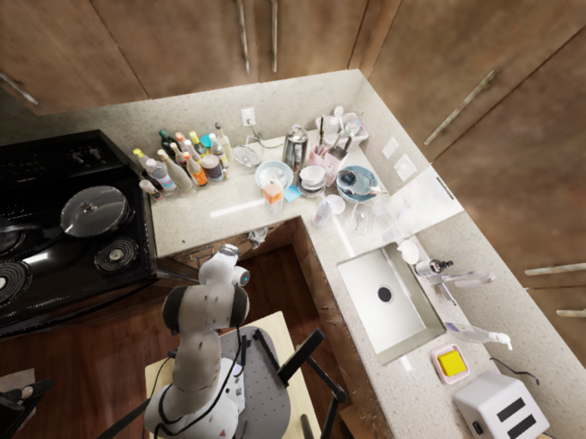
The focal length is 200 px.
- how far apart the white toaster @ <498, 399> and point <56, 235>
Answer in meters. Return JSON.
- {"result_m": 2.076}
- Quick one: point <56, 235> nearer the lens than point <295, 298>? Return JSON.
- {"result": true}
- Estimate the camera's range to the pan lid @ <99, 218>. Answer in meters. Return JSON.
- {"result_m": 0.915}
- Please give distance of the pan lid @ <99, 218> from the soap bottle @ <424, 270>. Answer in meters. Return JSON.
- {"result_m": 1.610}
